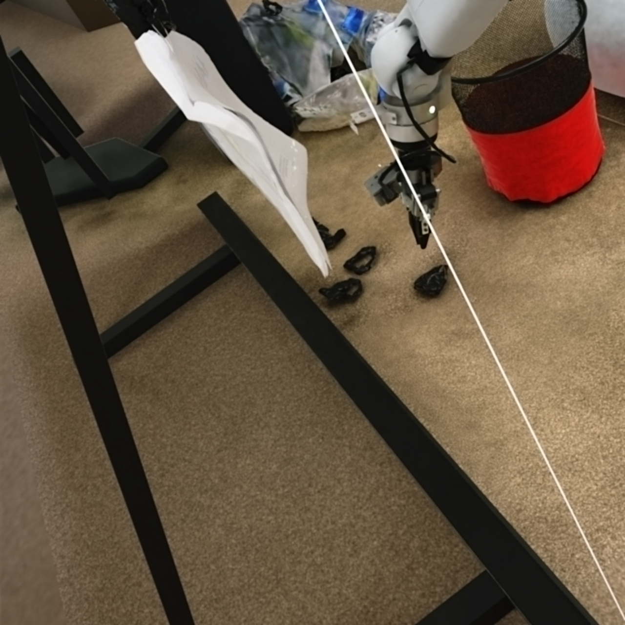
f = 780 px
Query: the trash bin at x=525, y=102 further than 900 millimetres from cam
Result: Yes.
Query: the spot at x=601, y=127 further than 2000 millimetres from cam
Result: No.
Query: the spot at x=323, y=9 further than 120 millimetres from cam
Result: Yes.
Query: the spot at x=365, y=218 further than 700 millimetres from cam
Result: Yes.
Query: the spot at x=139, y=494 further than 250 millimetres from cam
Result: Yes.
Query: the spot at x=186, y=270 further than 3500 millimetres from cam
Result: No.
